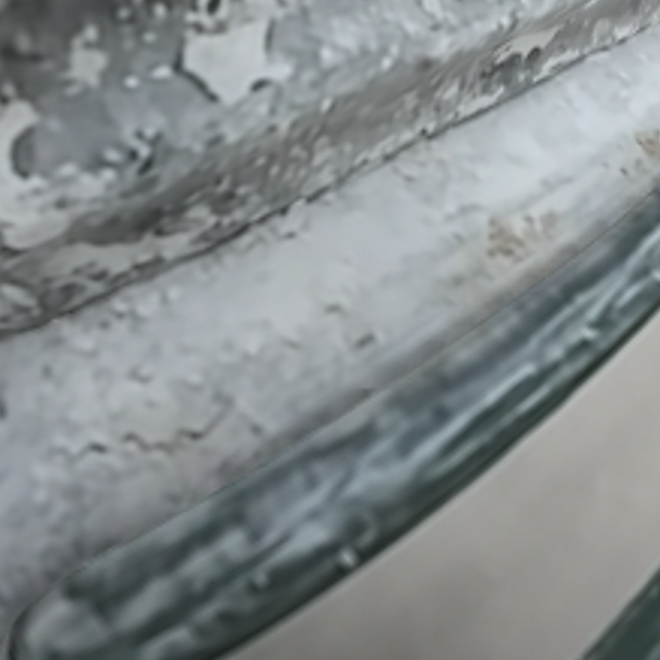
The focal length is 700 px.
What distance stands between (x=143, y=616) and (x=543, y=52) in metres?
0.214

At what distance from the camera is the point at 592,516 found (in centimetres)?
14.3

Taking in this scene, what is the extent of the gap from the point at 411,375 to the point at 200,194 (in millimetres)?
65

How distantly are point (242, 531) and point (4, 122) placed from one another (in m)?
0.090

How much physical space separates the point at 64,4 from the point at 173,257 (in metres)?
0.076

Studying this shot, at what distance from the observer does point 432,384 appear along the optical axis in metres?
0.157

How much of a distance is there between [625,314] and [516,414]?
4.5 cm

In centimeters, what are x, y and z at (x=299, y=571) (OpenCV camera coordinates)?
(-0.6, 4.6, 13.0)

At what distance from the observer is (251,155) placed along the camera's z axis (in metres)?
0.162

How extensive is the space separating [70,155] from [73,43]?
2.2 cm

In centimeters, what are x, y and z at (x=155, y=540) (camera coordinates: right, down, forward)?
(-3.3, 4.2, 13.2)

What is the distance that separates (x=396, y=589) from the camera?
5.22 inches

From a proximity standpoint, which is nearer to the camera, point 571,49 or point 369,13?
point 369,13

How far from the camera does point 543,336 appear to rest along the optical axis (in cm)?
16.5

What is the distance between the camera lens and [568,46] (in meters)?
0.236

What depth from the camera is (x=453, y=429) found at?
0.150 metres

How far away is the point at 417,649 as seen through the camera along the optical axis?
0.412 feet

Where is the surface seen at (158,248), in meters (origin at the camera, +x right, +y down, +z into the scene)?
(-0.042, -0.019, 0.168)

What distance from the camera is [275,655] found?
0.123m
